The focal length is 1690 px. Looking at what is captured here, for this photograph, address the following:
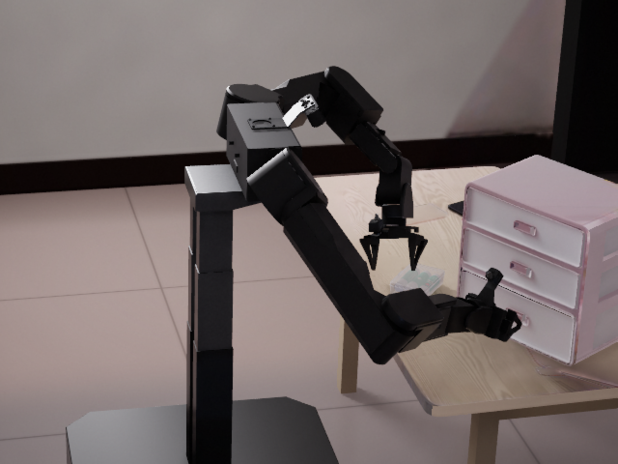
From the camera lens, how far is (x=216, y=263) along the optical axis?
355.8cm

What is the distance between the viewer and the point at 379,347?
318.7 centimetres

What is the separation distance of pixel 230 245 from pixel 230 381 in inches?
12.81

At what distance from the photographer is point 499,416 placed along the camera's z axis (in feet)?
11.63

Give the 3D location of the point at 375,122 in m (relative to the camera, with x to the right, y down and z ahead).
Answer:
(0.156, -0.258, 3.985)

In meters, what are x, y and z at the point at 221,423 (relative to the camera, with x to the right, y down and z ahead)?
(-0.192, 0.422, 3.719)

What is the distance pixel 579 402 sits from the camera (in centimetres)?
358.1

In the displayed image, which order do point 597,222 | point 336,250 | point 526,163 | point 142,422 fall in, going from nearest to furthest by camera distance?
point 336,250 < point 597,222 < point 526,163 < point 142,422

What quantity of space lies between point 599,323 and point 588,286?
141 mm

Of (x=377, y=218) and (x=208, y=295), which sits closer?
(x=208, y=295)

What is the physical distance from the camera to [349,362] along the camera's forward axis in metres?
4.64

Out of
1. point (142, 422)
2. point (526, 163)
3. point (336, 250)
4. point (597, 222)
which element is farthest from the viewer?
point (142, 422)

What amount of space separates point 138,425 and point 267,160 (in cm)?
90.9

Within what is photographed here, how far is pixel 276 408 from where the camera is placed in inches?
161.80

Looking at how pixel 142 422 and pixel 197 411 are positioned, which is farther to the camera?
pixel 142 422

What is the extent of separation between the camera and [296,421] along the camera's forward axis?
13.305ft

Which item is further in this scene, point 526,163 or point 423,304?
point 526,163

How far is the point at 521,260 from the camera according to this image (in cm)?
360.7

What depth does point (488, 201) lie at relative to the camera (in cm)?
363.1

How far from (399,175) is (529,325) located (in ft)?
1.59

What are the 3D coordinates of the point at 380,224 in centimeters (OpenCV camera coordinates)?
(16.3, -1.6, 381.8)

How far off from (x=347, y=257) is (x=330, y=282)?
58mm

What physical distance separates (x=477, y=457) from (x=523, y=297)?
358 mm
